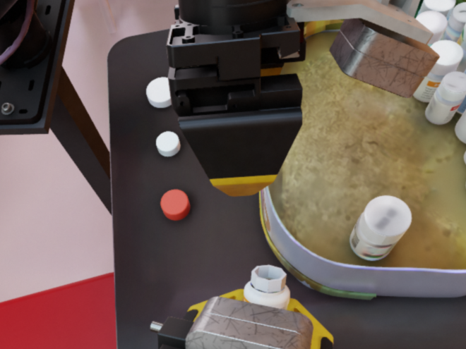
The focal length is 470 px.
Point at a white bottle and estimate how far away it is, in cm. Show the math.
Location: (356, 237)
Edge pixels: (353, 228), (386, 255)
Span in the image = √((386 - 353)² + (255 - 228)²) = 43 px
Real span ≈ 3.6 cm
Depth = focal length · real span / span in the image = 470 · 3.6 / 43 = 39.3 cm
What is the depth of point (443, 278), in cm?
34.8
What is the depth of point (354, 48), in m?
0.23
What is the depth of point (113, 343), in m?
0.76
